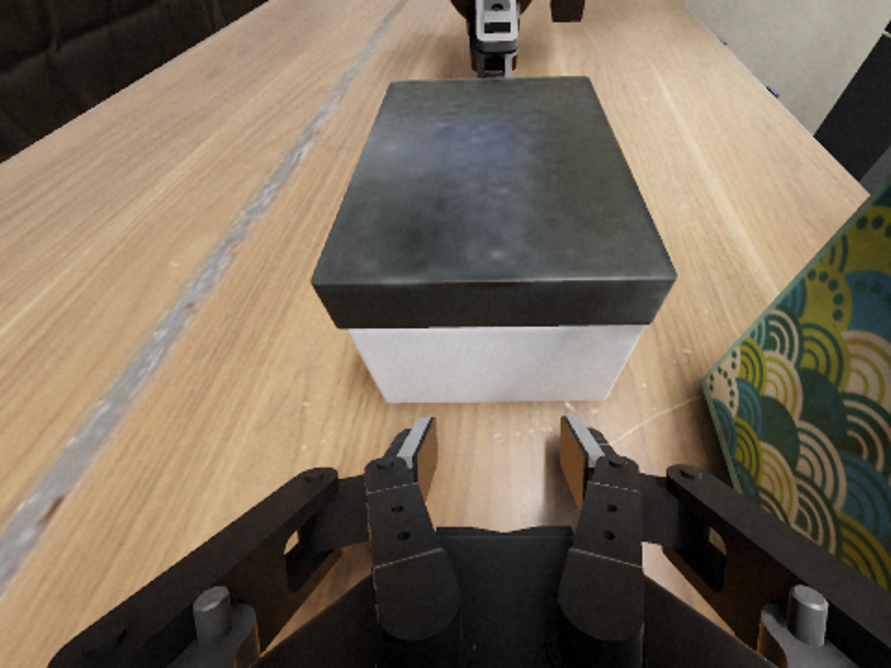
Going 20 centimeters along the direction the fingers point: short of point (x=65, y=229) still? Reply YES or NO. NO
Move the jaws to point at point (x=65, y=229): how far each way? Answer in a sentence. For the TCP to aim directly at point (x=65, y=229), the required in-plane correction is 31.8 centimeters left and 10.3 centimeters up.
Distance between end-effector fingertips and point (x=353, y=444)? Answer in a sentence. From the end effector fingertips to point (x=353, y=444) it is 6.9 centimeters.
